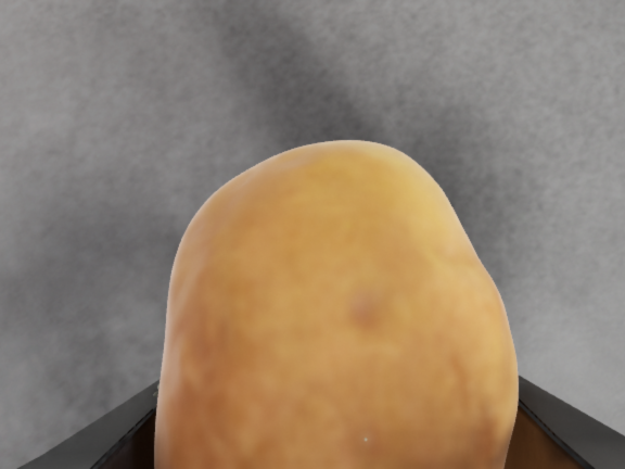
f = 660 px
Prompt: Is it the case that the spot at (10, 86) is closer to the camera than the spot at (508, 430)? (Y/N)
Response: N

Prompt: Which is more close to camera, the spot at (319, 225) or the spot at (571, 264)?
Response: The spot at (319, 225)

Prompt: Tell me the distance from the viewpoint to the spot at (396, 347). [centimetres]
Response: 9.3 cm

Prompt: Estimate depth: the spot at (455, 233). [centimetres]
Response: 10.5 cm

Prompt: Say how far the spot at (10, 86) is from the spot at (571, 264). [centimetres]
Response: 17.2 cm

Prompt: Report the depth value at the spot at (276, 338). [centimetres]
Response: 9.3 cm

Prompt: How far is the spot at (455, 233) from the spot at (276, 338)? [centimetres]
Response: 3.4 cm

